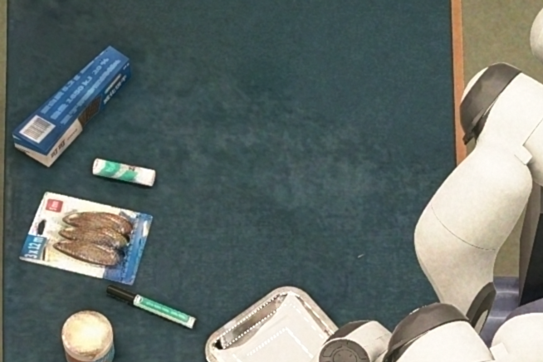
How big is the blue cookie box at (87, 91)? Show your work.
Real size: about 22.0 cm
Edge pixels: (26, 153), (124, 55)
Size in the image = sqrt((124 - 26)^2 + (153 - 55)^2) = 139 px
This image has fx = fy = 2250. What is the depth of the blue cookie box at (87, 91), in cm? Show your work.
Depth = focal length * real size / size in the image = 2250 * 22.0 / 139 = 356.1 cm
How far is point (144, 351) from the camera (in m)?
3.371
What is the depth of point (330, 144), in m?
3.541
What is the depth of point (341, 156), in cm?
353.1
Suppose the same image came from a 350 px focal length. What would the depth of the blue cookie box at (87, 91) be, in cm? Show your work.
Depth = focal length * real size / size in the image = 350 * 22.0 / 139 = 55.4 cm
